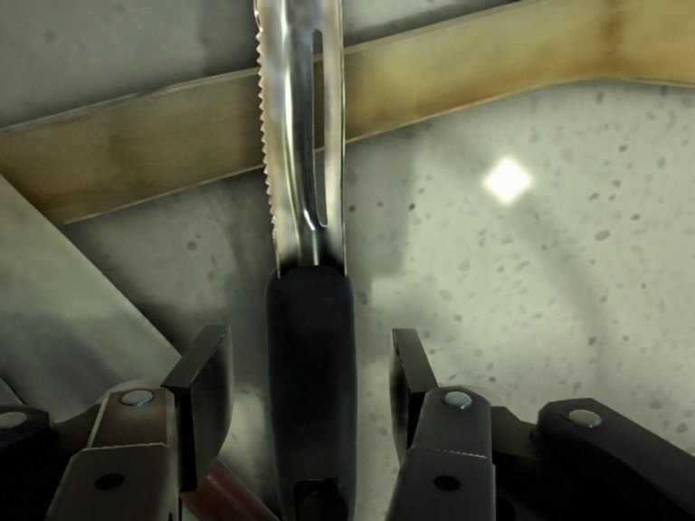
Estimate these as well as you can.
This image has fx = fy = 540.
Is the spot at (132, 67) set back farther from the camera than the spot at (166, 371)? Answer yes or no.

No.

Along the viewing direction, how far away is the spot at (520, 381)? Answer in a sentence.

The depth is 177mm.

Need depth of the spot at (504, 371) from the camera. Tell me briefly.

Roughly 176mm.

Compute the depth of the spot at (522, 42) in camera coordinates. Tell me briefly.

Depth: 127mm.

depth of the spot at (263, 277)
Answer in a sentence.

It's 162mm away.

How far from the camera would you say the spot at (577, 118) is? Tell me briefly.

Estimated at 146mm.

